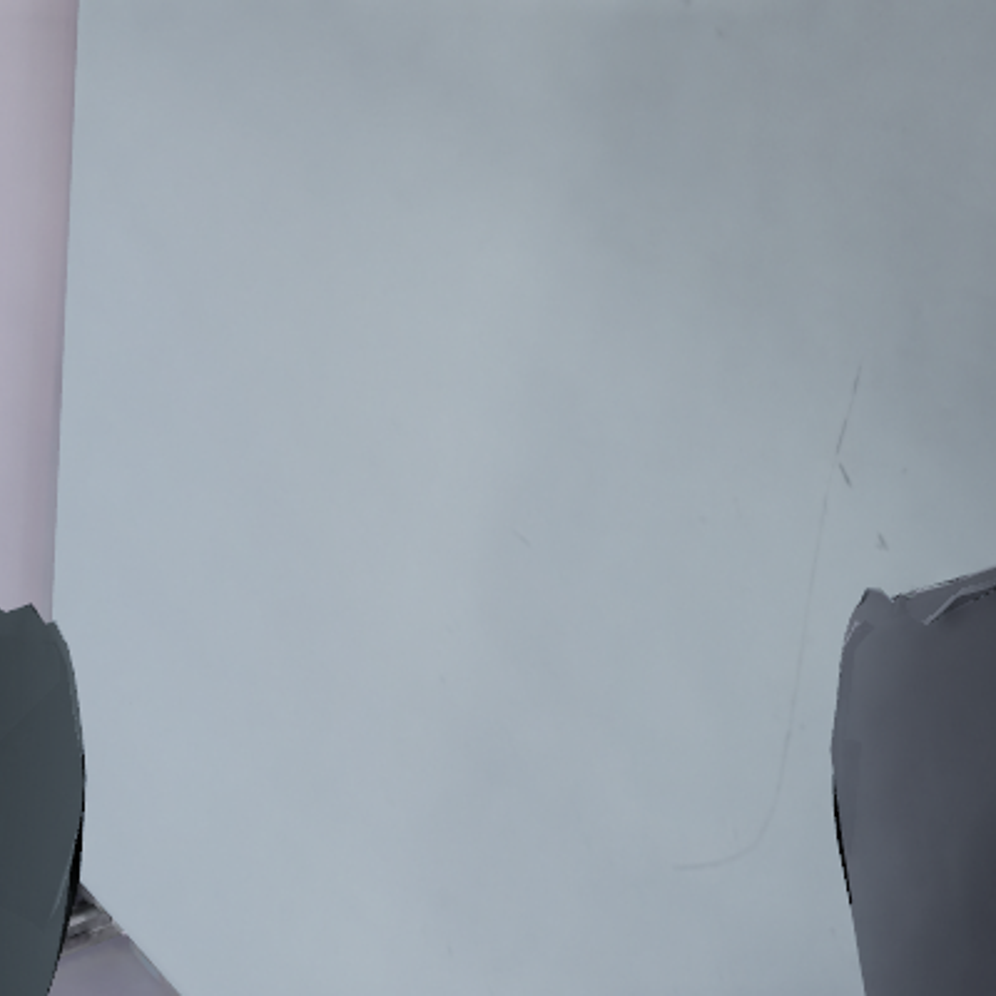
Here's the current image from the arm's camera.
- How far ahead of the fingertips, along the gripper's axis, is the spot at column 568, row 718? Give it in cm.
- 32.7 cm.
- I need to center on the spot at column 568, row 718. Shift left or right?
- Right.
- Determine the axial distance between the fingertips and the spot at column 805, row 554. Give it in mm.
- 288 mm.
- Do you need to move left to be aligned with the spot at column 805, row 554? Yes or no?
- No.
